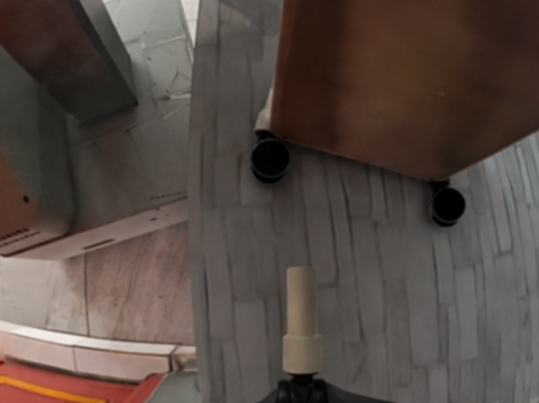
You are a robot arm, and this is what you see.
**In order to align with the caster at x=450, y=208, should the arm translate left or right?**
right

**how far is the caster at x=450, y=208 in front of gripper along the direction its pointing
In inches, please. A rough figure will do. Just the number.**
3

